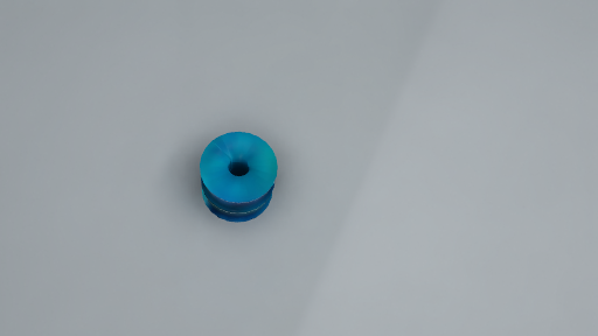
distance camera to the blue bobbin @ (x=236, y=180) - 144 mm
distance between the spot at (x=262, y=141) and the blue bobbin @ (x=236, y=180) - 13 mm
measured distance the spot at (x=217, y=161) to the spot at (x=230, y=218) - 19 mm
